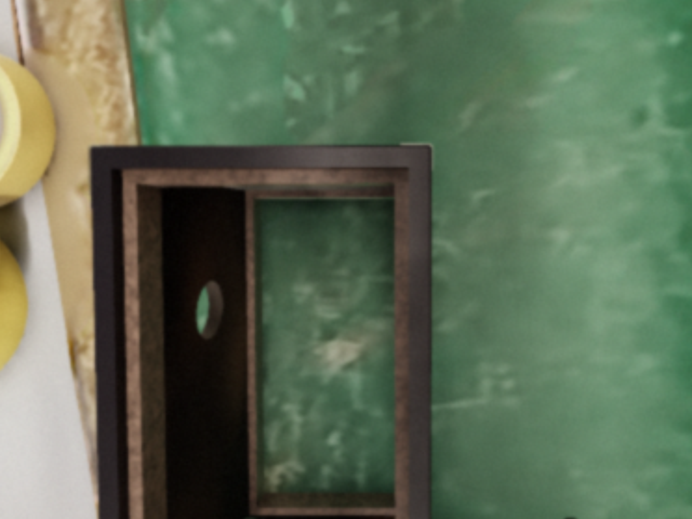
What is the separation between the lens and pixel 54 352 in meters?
0.29

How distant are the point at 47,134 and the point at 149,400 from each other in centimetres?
20.1

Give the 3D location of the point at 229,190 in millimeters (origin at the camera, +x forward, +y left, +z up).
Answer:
(226, 59, 39)

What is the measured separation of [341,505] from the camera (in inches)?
10.46

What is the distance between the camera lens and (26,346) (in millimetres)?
291

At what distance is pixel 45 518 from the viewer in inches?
11.91

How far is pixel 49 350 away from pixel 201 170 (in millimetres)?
220

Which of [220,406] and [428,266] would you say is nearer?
[428,266]

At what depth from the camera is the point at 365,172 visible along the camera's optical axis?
0.13 metres

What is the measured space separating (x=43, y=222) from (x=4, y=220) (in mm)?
25

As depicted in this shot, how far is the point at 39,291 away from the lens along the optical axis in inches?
11.25

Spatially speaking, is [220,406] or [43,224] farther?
[43,224]

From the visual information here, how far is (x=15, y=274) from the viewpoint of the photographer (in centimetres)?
28.1

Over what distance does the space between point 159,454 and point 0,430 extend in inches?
8.07

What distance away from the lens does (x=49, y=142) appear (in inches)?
10.58

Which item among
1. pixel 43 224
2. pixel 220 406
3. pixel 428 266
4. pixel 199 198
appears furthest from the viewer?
pixel 43 224

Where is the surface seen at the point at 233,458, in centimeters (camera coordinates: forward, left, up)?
(24.3, 5.7, -10.6)
